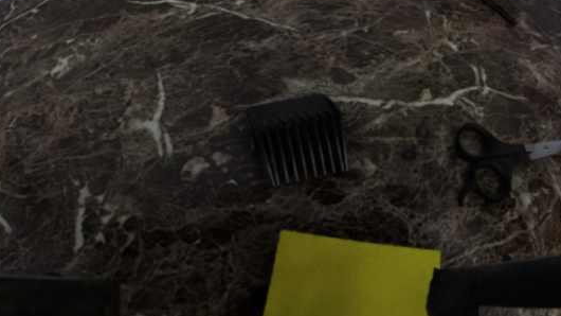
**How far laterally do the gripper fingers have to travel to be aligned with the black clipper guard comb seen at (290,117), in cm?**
Roughly 1.4 centimeters to the right for the black clipper guard comb seen at (290,117).

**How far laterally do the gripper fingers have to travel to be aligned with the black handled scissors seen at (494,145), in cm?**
Roughly 14.4 centimeters to the right for the black handled scissors seen at (494,145).

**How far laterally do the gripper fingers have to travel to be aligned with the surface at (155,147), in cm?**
Roughly 6.2 centimeters to the left for the surface at (155,147).

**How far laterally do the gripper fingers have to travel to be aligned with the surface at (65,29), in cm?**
Roughly 18.6 centimeters to the left for the surface at (65,29).

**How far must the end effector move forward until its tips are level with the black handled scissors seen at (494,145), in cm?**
8.3 centimeters or so.

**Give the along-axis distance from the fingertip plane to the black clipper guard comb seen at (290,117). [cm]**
9.3 centimeters ahead.

